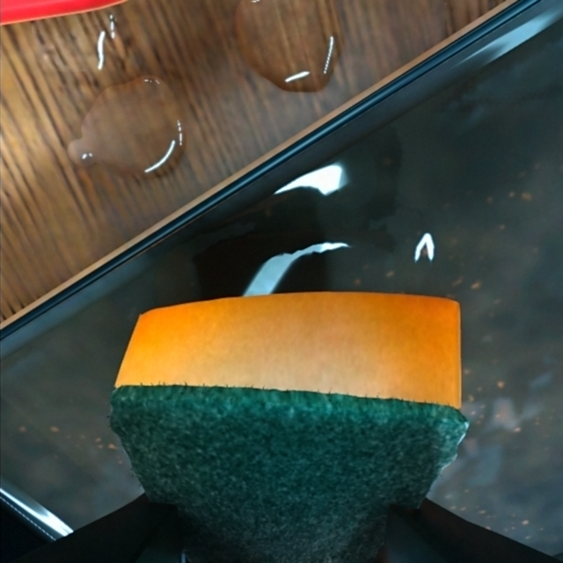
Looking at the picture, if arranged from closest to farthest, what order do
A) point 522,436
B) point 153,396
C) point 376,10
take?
point 153,396
point 376,10
point 522,436

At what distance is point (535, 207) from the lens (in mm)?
113

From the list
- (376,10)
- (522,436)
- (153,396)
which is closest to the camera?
(153,396)

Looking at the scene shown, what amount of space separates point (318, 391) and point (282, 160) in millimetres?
34

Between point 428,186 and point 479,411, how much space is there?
6.8 centimetres

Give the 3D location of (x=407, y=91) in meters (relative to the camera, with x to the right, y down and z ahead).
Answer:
(0.025, -0.038, 0.100)

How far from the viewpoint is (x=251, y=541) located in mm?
90

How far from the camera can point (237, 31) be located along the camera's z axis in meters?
0.104

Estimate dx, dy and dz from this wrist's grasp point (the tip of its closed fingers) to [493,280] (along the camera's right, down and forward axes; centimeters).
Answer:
(5.0, -4.9, 0.8)

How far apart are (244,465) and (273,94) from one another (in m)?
0.077

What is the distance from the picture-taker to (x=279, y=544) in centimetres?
9.1

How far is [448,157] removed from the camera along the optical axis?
0.107 metres

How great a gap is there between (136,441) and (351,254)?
63mm

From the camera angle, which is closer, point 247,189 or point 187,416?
point 187,416

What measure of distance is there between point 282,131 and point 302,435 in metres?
0.070

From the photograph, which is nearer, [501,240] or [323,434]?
[323,434]

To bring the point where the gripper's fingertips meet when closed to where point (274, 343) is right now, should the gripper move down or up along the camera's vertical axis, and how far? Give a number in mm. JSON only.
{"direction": "up", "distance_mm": 39}

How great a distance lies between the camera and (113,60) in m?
0.106

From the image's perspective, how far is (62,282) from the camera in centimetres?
13.0

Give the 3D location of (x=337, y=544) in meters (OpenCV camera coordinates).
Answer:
(0.010, 0.049, 0.093)

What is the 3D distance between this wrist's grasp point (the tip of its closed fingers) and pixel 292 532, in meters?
0.025

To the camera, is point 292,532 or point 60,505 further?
point 60,505

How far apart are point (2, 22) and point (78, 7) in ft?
0.048

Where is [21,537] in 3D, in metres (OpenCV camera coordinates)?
(-0.080, 0.079, 0.153)

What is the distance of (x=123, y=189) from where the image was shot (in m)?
0.119

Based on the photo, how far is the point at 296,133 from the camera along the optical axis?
0.372ft

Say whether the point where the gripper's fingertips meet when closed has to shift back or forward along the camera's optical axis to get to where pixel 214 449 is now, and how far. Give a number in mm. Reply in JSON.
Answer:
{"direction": "back", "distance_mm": 38}
